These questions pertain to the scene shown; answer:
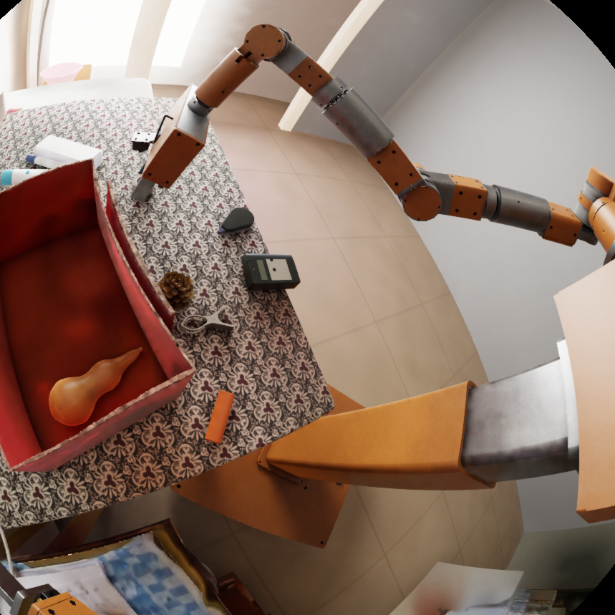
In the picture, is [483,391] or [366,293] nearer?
[483,391]

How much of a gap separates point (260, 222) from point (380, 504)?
1645 millimetres

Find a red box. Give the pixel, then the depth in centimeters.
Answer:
[77, 282], 28.3 centimeters

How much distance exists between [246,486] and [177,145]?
841 millimetres

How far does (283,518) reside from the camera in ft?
2.326

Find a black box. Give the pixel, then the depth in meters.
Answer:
(278,273), 0.435 meters

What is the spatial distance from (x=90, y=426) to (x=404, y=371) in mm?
1681

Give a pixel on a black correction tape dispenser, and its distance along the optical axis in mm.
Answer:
(245, 218), 460 mm

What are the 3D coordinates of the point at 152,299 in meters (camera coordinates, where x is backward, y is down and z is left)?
(-0.238, -0.008, 0.145)

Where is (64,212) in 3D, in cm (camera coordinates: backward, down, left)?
(-26.0, -13.0, 31.5)

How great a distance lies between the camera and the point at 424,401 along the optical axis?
41.5 cm

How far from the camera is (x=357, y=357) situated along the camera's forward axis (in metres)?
1.477

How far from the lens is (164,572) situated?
198mm

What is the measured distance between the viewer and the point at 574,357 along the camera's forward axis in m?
0.214

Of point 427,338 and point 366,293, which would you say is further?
point 427,338

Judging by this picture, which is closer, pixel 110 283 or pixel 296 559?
pixel 110 283

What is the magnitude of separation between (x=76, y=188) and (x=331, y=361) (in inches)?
49.92

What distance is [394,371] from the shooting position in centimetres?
158.3

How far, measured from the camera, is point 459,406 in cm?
34.7

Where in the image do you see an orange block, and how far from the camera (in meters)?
(214, 434), 0.296 meters

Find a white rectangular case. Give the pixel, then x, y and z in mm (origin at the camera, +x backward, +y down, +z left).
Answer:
[71,155], at (-311, -265, 389)

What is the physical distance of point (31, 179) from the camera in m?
0.183
